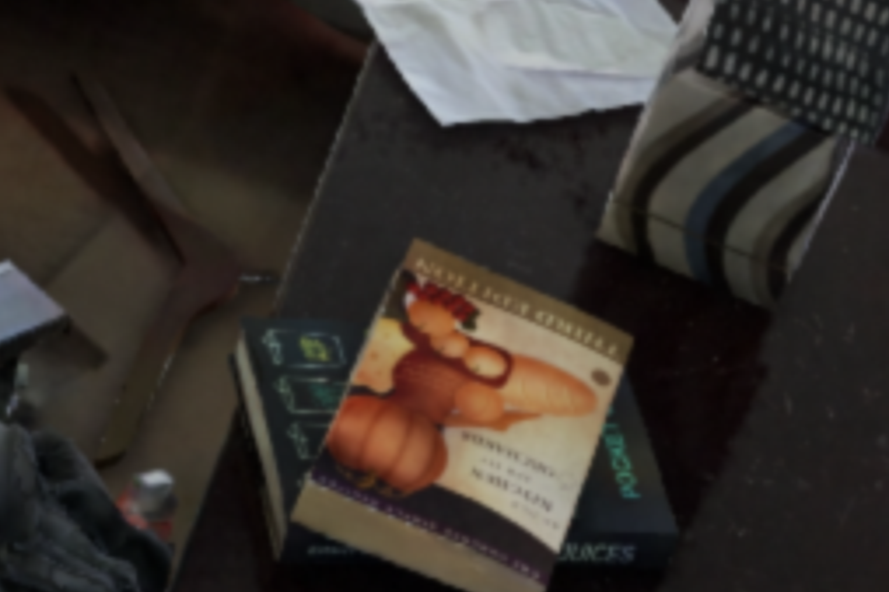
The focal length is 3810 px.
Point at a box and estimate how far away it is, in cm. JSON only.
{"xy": [817, 12], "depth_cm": 207.4}
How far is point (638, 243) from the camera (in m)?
2.19
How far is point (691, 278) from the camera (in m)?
2.20
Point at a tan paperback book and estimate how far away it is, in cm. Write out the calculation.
Location: (414, 446)
Edge pixels: (350, 378), (583, 476)
Span in pixels = √((583 - 350)² + (476 - 378)²) = 253 px
Real span ≈ 13.1 cm
Depth = focal length · real span / span in pixels = 3810 · 13.1 / 253 = 197.3 cm
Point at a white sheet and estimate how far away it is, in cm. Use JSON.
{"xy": [481, 19], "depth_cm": 232.3}
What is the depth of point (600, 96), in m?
2.29
